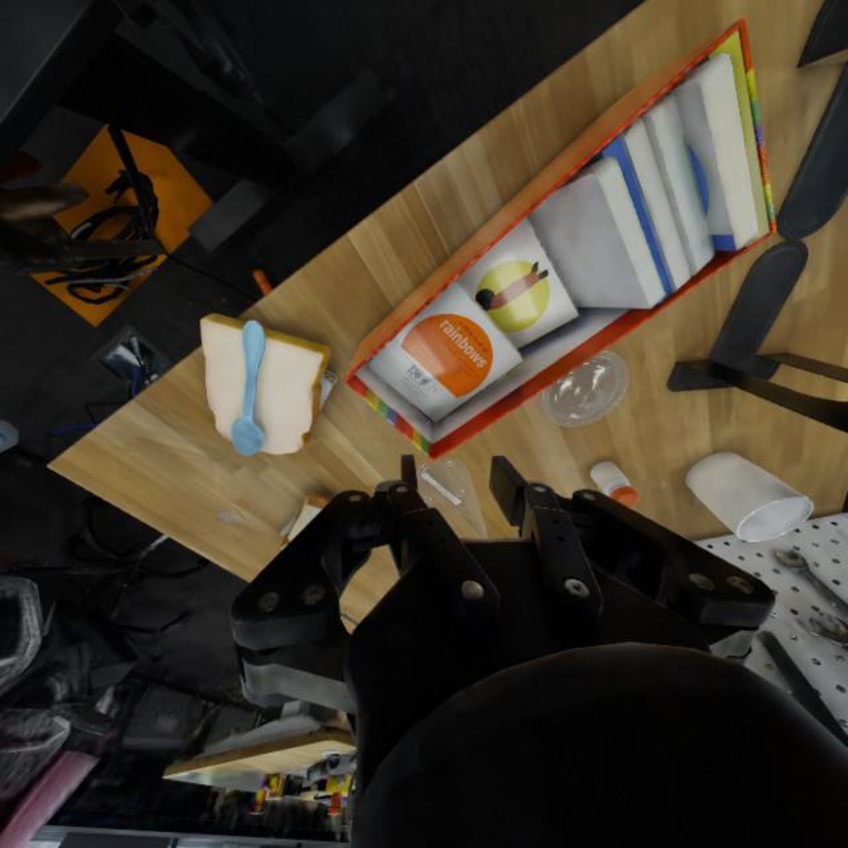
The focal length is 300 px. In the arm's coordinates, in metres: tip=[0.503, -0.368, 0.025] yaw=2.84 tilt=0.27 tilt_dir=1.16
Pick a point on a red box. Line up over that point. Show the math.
Red box: at (562, 343)
Going straight down, the gripper lands at: (438, 385)
Error right in the image ~ 0.101 m
Error up in the image ~ 0.044 m
Image right, in the arm's axes = (cos(yaw), sin(yaw)) = (cos(2.84), sin(2.84)) = (-0.955, 0.297)
Image up, in the arm's axes = (-sin(yaw), cos(yaw)) = (-0.297, -0.955)
Move = error right * image right + error up * image up = 0.101 * (-0.955, 0.297) + 0.044 * (-0.297, -0.955) = (-0.110, -0.012) m
New position = tip + move = (0.503, -0.368) + (-0.110, -0.012) = (0.393, -0.380) m
Length of the move = sqrt((-0.110)**2 + (-0.012)**2) = 0.111 m
Lined up to begin with (within 0.02 m)? 0.111 >= 0.02, so no
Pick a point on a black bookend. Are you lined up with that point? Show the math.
Black bookend: at (741, 369)
Going straight down, the gripper lands at: (438, 385)
Error right in the image ~ 0.339 m
Error up in the image ~ 0.009 m
Image right, in the arm's axes = (cos(yaw), sin(yaw)) = (cos(2.84), sin(2.84)) = (-0.955, 0.297)
Image up, in the arm's axes = (-sin(yaw), cos(yaw)) = (-0.297, -0.955)
Move = error right * image right + error up * image up = 0.339 * (-0.955, 0.297) + 0.009 * (-0.297, -0.955) = (-0.326, 0.092) m
New position = tip + move = (0.503, -0.368) + (-0.326, 0.092) = (0.177, -0.276) m
Length of the move = sqrt((-0.326)**2 + 0.092**2) = 0.339 m
Lined up (within 0.02 m)? 0.339 >= 0.02, so no
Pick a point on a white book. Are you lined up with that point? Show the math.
White book: at (583, 210)
Going straight down, the gripper lands at: (438, 385)
Error right in the image ~ 0.073 m
Error up in the image ~ 0.131 m
Image right, in the arm's axes = (cos(yaw), sin(yaw)) = (cos(2.84), sin(2.84)) = (-0.955, 0.297)
Image up, in the arm's axes = (-sin(yaw), cos(yaw)) = (-0.297, -0.955)
Move = error right * image right + error up * image up = 0.073 * (-0.955, 0.297) + 0.131 * (-0.297, -0.955) = (-0.109, -0.103) m
New position = tip + move = (0.503, -0.368) + (-0.109, -0.103) = (0.394, -0.471) m
Length of the move = sqrt((-0.109)**2 + (-0.103)**2) = 0.150 m
Lined up (within 0.02 m)? 0.150 >= 0.02, so no
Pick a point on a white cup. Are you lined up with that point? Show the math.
White cup: at (714, 482)
Going straight down, the gripper lands at: (438, 385)
Error right in the image ~ 0.363 m
Error up in the image ~ -0.129 m
Image right, in the arm's axes = (cos(yaw), sin(yaw)) = (cos(2.84), sin(2.84)) = (-0.955, 0.297)
Image up, in the arm's axes = (-sin(yaw), cos(yaw)) = (-0.297, -0.955)
Move = error right * image right + error up * image up = 0.363 * (-0.955, 0.297) + (-0.129) * (-0.297, -0.955) = (-0.308, 0.231) m
New position = tip + move = (0.503, -0.368) + (-0.308, 0.231) = (0.195, -0.137) m
Length of the move = sqrt((-0.308)**2 + 0.231**2) = 0.385 m
Lined up (within 0.02 m)? 0.385 >= 0.02, so no
